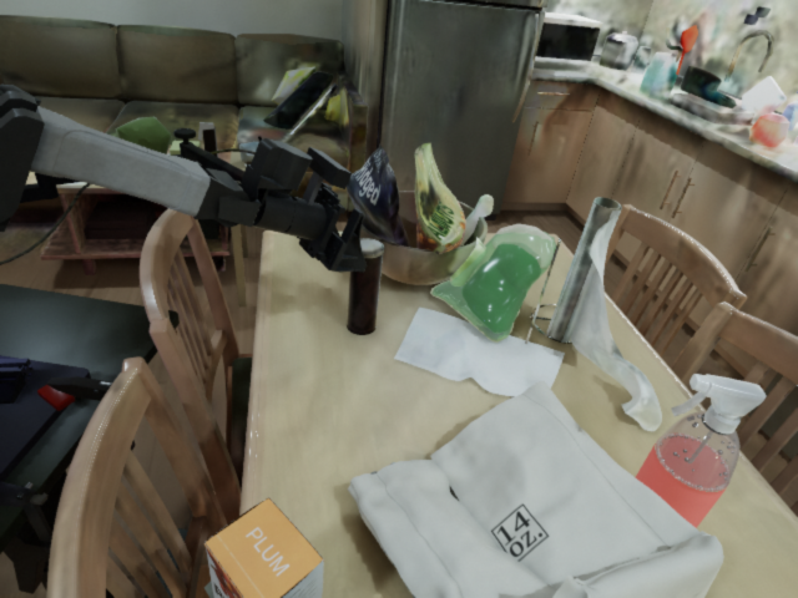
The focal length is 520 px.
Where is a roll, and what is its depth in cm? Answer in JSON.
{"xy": [586, 332], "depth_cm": 92.7}
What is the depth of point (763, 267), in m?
1.97
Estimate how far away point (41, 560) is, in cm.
61.2
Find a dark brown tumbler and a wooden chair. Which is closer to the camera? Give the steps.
Dark brown tumbler: pixel (362, 300), depth ~ 90.6 cm
Wooden chair: pixel (90, 490), depth ~ 53.9 cm
Depths: 53.9 < 90.6
Closer: wooden chair
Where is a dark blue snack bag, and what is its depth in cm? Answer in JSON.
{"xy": [375, 188], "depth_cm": 92.9}
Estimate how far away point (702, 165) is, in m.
2.23
